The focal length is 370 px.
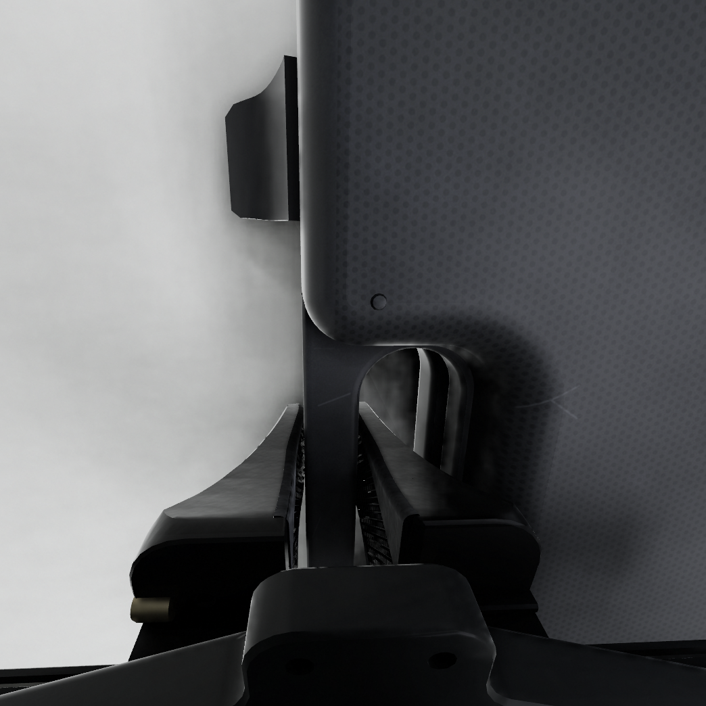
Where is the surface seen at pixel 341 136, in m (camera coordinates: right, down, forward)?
(-0.002, -0.033, 0.059)

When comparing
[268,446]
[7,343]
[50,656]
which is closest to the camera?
[268,446]

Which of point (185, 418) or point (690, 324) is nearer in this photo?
point (690, 324)

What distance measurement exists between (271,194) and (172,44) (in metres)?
0.056

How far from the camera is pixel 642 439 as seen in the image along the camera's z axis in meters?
0.080

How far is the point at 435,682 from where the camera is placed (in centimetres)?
3.2

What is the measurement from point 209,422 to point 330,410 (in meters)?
0.062

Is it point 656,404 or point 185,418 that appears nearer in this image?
point 656,404

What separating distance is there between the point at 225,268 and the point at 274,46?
0.061 meters

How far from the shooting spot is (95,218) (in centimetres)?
10.8

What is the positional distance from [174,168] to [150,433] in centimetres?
8.8

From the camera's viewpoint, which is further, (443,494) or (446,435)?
(446,435)

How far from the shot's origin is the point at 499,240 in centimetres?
6.6

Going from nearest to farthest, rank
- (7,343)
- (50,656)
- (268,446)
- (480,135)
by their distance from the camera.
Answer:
(480,135) → (268,446) → (7,343) → (50,656)

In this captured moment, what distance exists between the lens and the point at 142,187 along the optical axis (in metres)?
0.108

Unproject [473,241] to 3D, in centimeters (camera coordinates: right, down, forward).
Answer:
(2.0, -1.8, 6.5)

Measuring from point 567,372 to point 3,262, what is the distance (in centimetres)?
15.8

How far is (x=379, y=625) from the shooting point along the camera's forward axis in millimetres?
29

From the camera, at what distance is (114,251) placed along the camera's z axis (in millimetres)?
111

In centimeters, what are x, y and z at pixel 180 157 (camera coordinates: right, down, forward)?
(-5.1, -5.7, 10.7)

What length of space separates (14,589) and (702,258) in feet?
0.792

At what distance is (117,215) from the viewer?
109mm

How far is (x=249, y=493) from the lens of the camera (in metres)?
0.067
